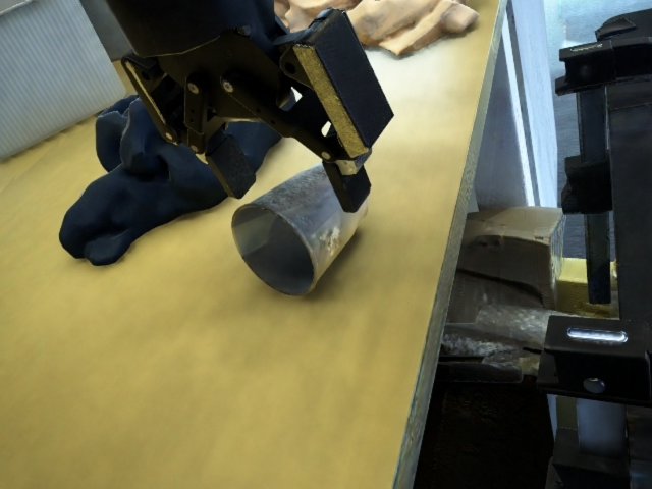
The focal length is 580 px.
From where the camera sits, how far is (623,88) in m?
0.422

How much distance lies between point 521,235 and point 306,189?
1.751 feet

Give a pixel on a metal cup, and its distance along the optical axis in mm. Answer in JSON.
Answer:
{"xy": [288, 227], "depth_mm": 387}

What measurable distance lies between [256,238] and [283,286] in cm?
3.6

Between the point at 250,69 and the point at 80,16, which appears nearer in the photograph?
the point at 250,69

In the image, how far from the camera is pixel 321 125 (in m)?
0.283

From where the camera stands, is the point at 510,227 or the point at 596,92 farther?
the point at 510,227

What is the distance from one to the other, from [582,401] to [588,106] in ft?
0.837

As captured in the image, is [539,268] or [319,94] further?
[539,268]

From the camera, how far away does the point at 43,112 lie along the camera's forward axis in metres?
0.771

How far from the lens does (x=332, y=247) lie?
0.340 m

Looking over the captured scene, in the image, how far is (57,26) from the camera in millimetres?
732

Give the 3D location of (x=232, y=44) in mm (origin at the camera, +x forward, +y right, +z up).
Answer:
(264, -43, 91)

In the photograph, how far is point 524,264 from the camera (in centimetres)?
79.9

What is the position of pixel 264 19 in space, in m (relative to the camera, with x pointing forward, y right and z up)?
(0.257, -0.027, 0.100)

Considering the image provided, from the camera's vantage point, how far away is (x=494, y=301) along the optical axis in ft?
2.784

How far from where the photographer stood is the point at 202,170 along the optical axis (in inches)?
18.10
